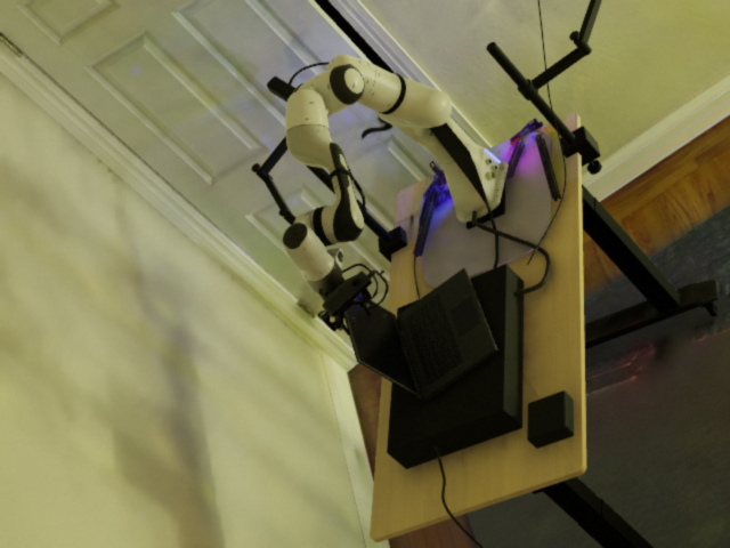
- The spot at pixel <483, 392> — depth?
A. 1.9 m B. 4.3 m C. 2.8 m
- B
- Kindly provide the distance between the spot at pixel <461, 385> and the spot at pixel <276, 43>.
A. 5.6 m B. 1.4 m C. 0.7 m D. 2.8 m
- B
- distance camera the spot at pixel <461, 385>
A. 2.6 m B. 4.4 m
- B
